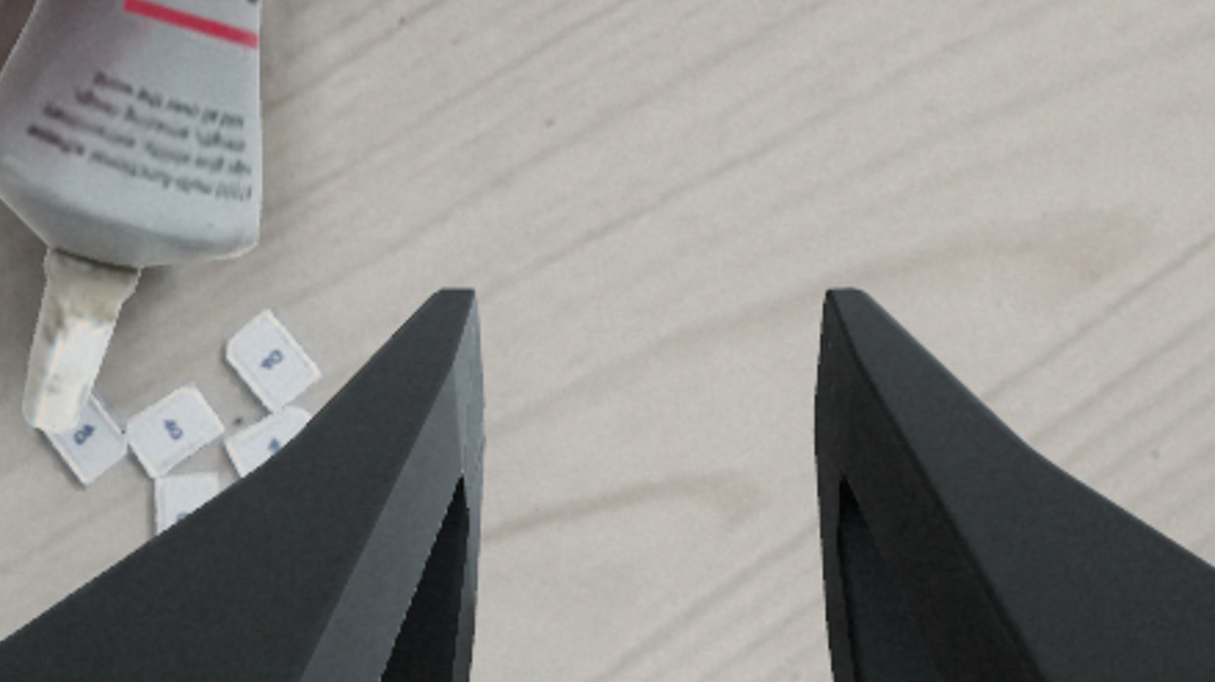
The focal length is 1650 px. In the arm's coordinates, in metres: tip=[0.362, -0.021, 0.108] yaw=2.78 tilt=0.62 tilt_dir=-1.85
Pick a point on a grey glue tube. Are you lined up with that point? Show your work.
Grey glue tube: pixel (133, 156)
Spot straight below the gripper: (682, 290)
Error right in the image ≈ -0.063 m
Error up in the image ≈ 0.018 m
Image right, in the arm's axes = (cos(yaw), sin(yaw)) = (cos(2.78), sin(2.78)) = (-0.935, 0.354)
Image up, in the arm's axes = (-sin(yaw), cos(yaw)) = (-0.354, -0.935)
Move = error right * image right + error up * image up = -0.063 * (-0.935, 0.354) + 0.018 * (-0.354, -0.935) = (0.053, -0.039) m
Target = tip + move = (0.362, -0.021) + (0.053, -0.039) = (0.415, -0.060) m
Distance to move = sqrt(0.053^2 + (-0.039)^2) = 0.066 m
Lined up (within 0.02 m)? 0.066 >= 0.02, so no
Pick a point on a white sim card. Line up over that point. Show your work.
White sim card: pixel (285, 379)
Spot straight below the gripper: (682, 290)
Error right in the image ≈ -0.056 m
Error up in the image ≈ -0.013 m
Image right, in the arm's axes = (cos(yaw), sin(yaw)) = (cos(2.78), sin(2.78)) = (-0.935, 0.354)
Image up, in the arm's axes = (-sin(yaw), cos(yaw)) = (-0.354, -0.935)
Move = error right * image right + error up * image up = -0.056 * (-0.935, 0.354) + (-0.013) * (-0.354, -0.935) = (0.057, -0.008) m
Target = tip + move = (0.362, -0.021) + (0.057, -0.008) = (0.419, -0.029) m
Distance to move = sqrt(0.057^2 + (-0.008)^2) = 0.058 m
Already lined up (within 0.02 m)? 0.058 >= 0.02, so no
